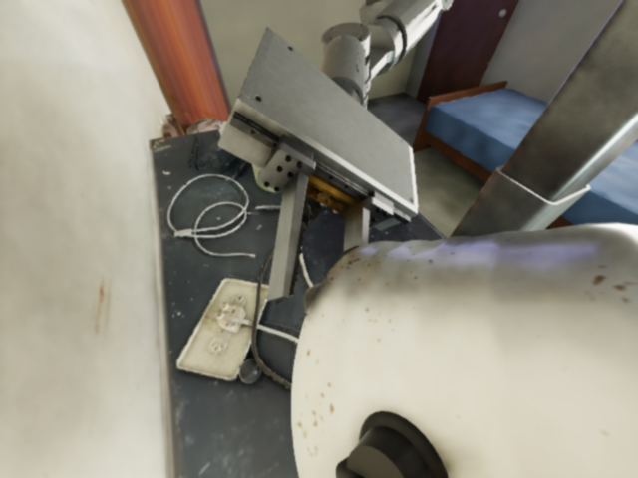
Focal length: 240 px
Input: Work out whether the white cable at (185, 233) or the dark power cord at (253, 335) is the more distant one.
Output: The white cable
Input: Under 400 mm from the camera, the spot at (180, 163)?
Output: No
Input: Can you tell how far the cream socket plate at (219, 342) is from the camera? Measure in millimetres.
Output: 280 mm
Input: Is the spot at (566, 173) or is the spot at (512, 395) the farther one from the camera?
Output: The spot at (566, 173)
